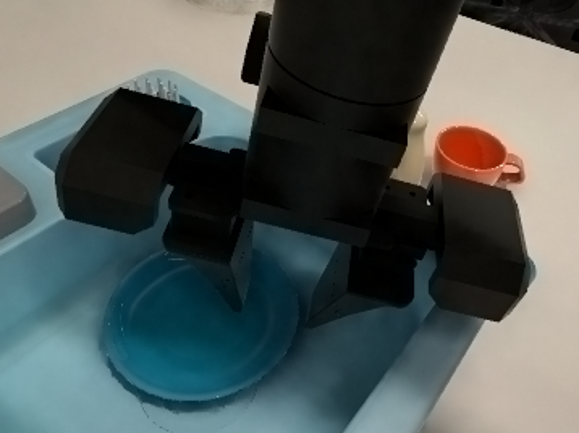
Query: What distance is the orange mug located at (482, 160) from the camera at?
Result: The distance from the camera to the orange mug located at (482, 160) comes out to 457 mm.
Query: How far is the surface at (49, 26) beyond the surface at (2, 375) as seen from the camera?
Result: How much farther the surface at (49, 26) is than the surface at (2, 375) from the camera: 315 mm.
Query: How far from the camera would you say the surface at (473, 348) is?
Result: The range from the camera to the surface at (473, 348) is 351 mm.
Query: distance from camera to the surface at (78, 25)?
Result: The surface at (78, 25) sits 610 mm from the camera.
Query: Of the surface at (291, 139) and the surface at (317, 288), which has the smaller depth?
Result: In the comparison between the surface at (291, 139) and the surface at (317, 288), the closer to the camera is the surface at (291, 139).
